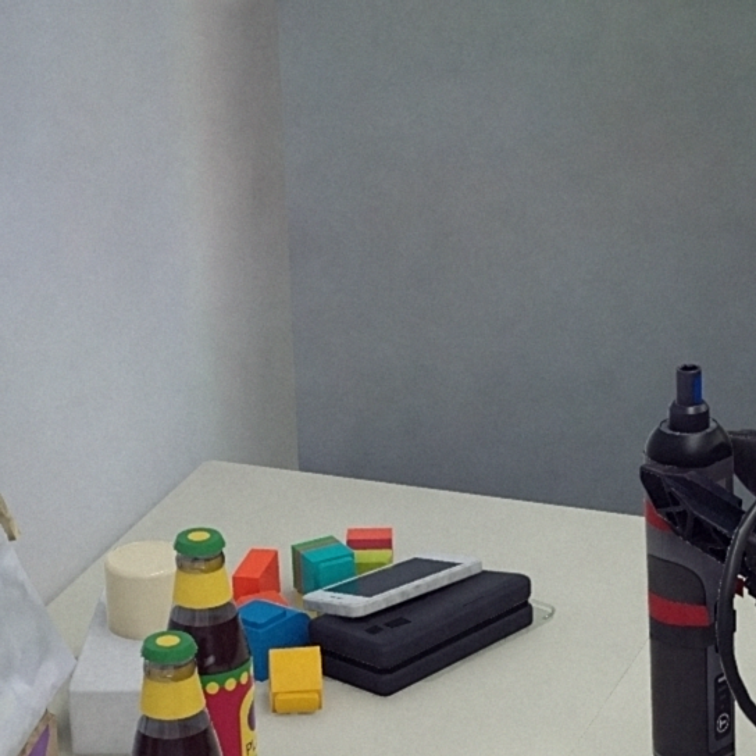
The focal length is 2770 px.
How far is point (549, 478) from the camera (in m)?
2.163
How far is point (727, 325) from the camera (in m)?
2.121
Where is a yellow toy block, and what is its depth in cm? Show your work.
Position in the image: (303, 677)
Edge pixels: (296, 647), (296, 712)
Size in pixels = 712 − 647 = 65 px
True size ≈ 4.3 cm
Distance = focal length × true size / size in pixels = 2770 × 4.3 / 65 = 183.2 cm
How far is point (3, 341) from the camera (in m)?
1.841
